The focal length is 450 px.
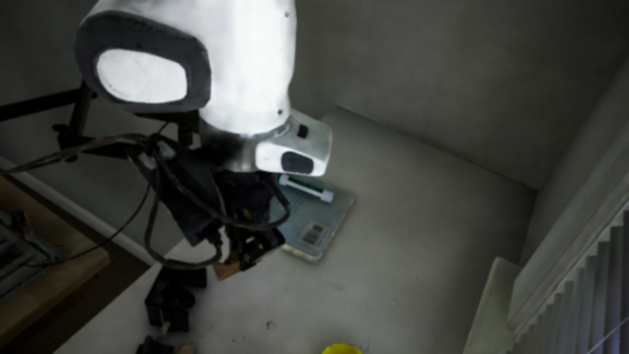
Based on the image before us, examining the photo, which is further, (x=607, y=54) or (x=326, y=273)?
(x=607, y=54)

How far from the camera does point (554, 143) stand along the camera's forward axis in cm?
80.7

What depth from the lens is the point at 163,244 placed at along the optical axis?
5.769 ft

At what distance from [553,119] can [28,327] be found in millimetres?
1004

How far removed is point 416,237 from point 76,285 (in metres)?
0.642

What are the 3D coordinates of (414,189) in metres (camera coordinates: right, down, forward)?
(0.184, 0.023, 0.823)

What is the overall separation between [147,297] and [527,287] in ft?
1.472

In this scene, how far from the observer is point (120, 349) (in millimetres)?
530

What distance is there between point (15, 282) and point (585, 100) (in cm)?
103.2

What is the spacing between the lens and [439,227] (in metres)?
0.757

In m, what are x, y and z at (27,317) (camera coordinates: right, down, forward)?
(-0.499, 0.243, 0.774)

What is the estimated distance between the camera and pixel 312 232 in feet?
2.266

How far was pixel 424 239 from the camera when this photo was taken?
732mm

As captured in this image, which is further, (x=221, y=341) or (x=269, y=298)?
(x=269, y=298)

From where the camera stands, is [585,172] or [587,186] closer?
[587,186]

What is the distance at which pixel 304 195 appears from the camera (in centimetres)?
75.1

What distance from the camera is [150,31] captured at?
33.2cm
